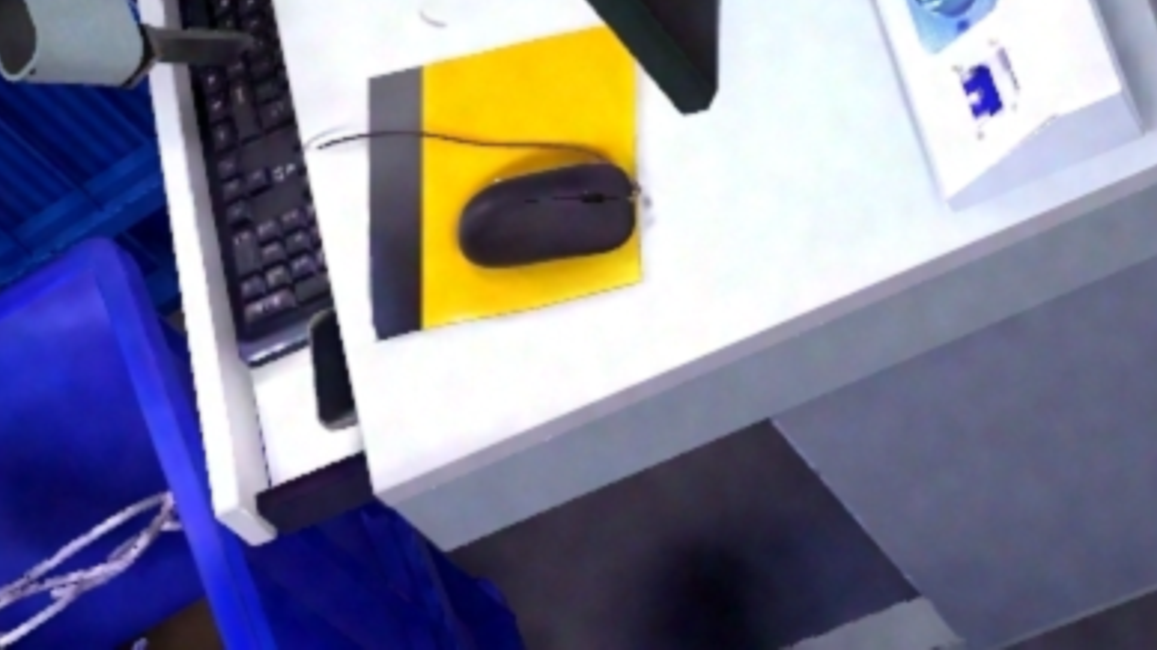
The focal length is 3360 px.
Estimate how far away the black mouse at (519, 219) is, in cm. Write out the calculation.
True size ≈ 11.3 cm
Edge pixels: (456, 229), (634, 202)
Size in the image = √((634 − 456)² + (229 − 202)²) = 180 px
Distance = focal length × true size ÷ size in the image = 3360 × 11.3 ÷ 180 = 210.9 cm
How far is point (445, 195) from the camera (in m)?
2.147
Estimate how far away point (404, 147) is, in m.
2.176
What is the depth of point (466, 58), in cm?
219.2
